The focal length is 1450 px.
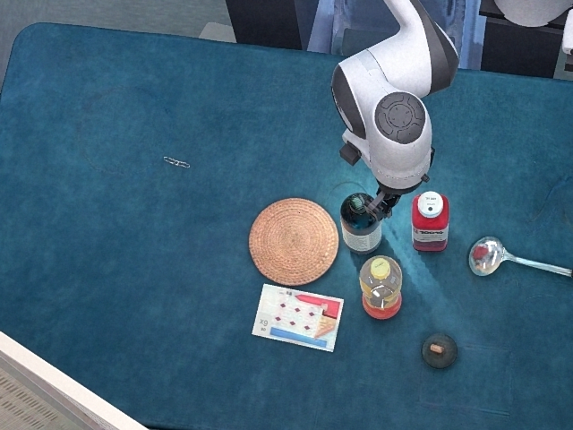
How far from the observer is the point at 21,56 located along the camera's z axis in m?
2.66

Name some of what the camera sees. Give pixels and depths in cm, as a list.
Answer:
- round dark grey lid (436, 355): 240.9 cm
- round woven coaster (275, 246): 249.7 cm
- silver ladle (485, 258): 242.6 cm
- fruit drink bottle (375, 292): 228.4 cm

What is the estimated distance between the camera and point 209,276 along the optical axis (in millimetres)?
2498

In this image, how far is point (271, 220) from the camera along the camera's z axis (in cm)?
251.2

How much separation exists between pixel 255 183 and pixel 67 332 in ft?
1.37

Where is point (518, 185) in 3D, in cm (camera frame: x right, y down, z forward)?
(40.2, -5.0, 250.3)

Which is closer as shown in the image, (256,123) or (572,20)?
(572,20)

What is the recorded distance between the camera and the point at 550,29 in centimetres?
259.0

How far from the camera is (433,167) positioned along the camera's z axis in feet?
8.29

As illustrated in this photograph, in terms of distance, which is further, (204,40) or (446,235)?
(204,40)

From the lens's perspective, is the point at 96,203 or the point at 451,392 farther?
the point at 96,203

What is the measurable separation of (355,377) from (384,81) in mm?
640

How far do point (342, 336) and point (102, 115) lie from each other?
1.959 ft

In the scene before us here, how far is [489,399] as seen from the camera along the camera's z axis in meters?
2.39

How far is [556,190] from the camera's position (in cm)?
249.5

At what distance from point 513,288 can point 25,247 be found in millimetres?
851

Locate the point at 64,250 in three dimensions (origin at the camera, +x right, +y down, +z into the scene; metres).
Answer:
(-0.388, 0.062, 2.534)

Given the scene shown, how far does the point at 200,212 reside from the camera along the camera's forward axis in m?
2.54
